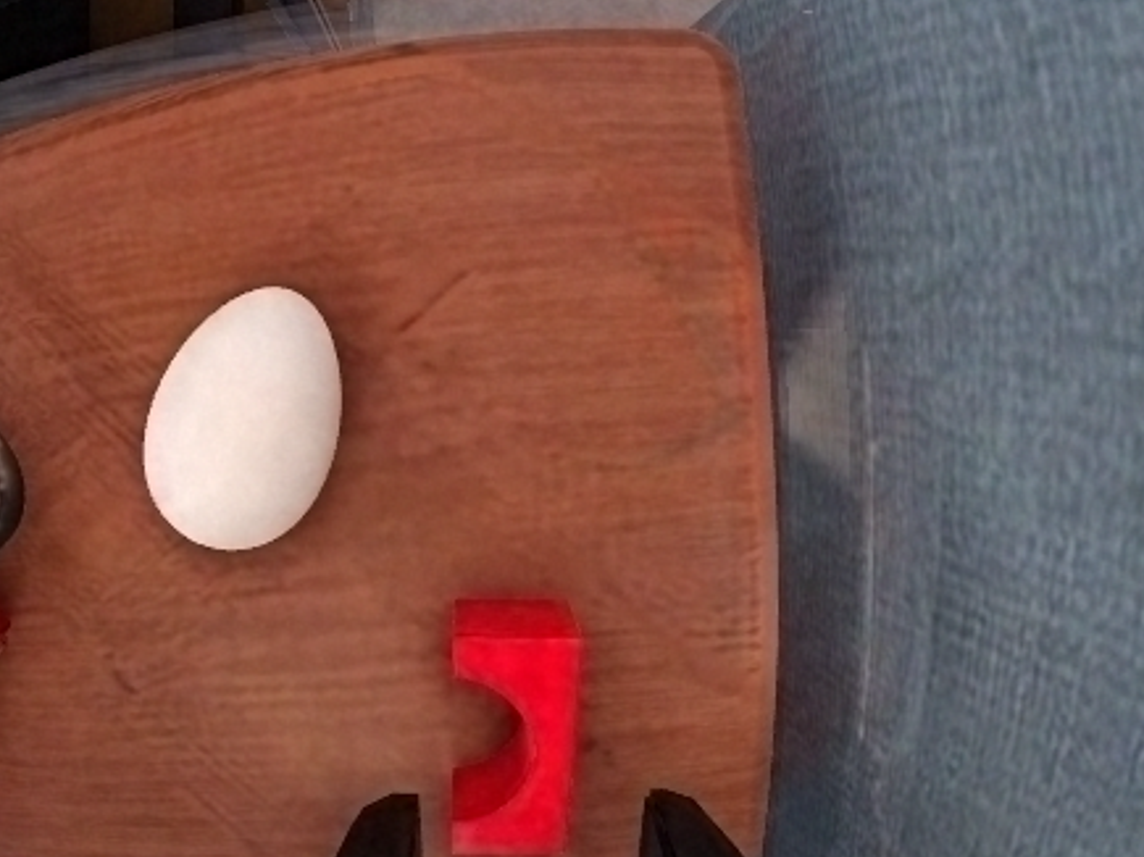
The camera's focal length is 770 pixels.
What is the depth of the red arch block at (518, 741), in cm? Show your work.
Real span: about 6.4 cm
Edges: (518, 600), (518, 854)
Apparent span = 854 - 600 = 254 px
Depth = focal length * real span / apparent span = 770 * 6.4 / 254 = 19.4 cm
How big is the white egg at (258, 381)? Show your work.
Real span: about 5.6 cm
Edges: (205, 543), (290, 289)
Apparent span = sqrt((290 - 205)^2 + (543 - 289)^2) = 268 px
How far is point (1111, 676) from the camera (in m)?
0.150
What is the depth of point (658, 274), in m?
0.176
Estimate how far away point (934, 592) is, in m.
0.212
